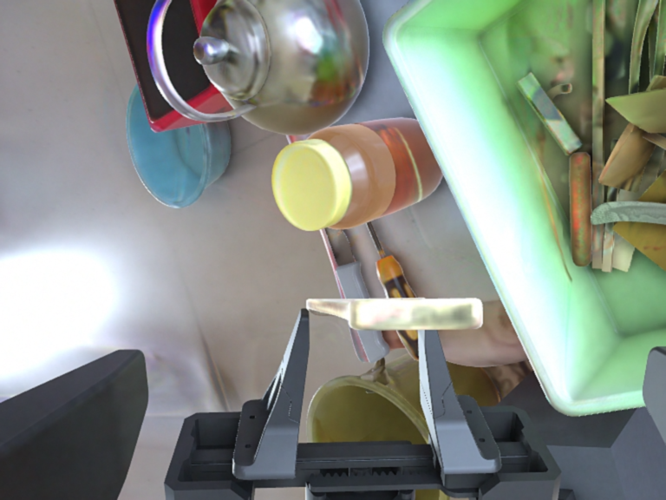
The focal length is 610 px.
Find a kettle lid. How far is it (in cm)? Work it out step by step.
Pixel: (238, 71)
Opposite edges: (193, 49), (269, 49)
Apparent size = 269 − 193 = 76 px
Physical size ≈ 6.6 cm
Depth = focal length × physical size / apparent size = 610 × 6.6 / 76 = 53.0 cm
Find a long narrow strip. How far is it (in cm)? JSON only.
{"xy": [601, 14], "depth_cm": 44.2}
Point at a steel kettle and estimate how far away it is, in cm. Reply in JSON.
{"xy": [336, 52], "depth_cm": 54.4}
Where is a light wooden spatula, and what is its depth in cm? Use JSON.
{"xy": [449, 311], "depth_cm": 11.0}
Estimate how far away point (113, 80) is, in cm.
172.9
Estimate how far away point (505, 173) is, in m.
0.472
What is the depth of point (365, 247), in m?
0.657
